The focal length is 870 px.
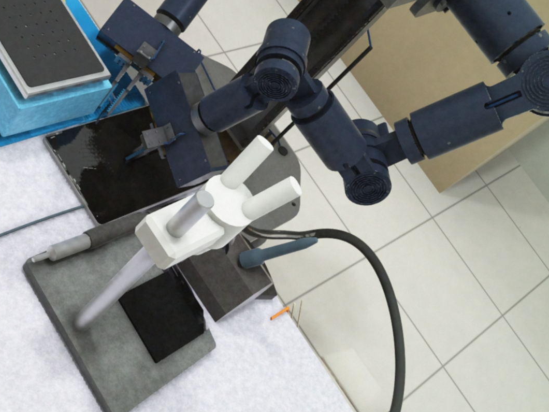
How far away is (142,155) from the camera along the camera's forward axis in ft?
4.437

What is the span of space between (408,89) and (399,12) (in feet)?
0.911

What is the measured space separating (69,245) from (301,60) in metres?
0.409

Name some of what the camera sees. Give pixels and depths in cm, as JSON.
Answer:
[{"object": "thin blue-grey rod", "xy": [70, 209], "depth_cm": 127.9}, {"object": "hot air gun", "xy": [52, 252], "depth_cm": 118.4}, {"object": "white grey stand", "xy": [161, 329], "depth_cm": 124.5}, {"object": "blue heating machine", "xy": [14, 23], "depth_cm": 124.7}]

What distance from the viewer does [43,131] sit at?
1.325m

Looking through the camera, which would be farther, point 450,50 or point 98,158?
point 450,50

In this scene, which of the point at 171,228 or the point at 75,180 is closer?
the point at 171,228

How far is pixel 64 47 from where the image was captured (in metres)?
1.278

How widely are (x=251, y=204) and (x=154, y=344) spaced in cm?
30.1

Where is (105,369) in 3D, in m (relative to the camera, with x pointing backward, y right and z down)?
(-1.168, -0.226, 0.219)

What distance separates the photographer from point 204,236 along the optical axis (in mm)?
1014

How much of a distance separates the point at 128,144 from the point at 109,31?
182 mm

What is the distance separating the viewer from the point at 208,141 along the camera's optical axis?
1.275m

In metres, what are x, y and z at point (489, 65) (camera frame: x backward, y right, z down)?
(-2.937, 0.723, -0.471)

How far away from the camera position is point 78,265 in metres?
1.225

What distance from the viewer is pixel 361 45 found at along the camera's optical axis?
10.576 ft

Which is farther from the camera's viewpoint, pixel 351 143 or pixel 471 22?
pixel 471 22

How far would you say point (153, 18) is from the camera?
1.414 meters
